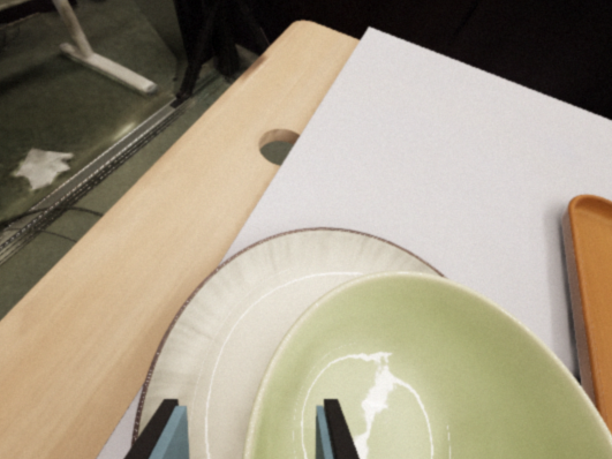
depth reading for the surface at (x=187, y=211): 19.7 centimetres
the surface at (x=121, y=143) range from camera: 88.1 centimetres
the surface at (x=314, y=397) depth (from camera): 12.7 centimetres
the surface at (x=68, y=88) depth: 100.5 centimetres
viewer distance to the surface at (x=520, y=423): 11.6 centimetres
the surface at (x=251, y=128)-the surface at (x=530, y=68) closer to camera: The surface at (x=251, y=128)
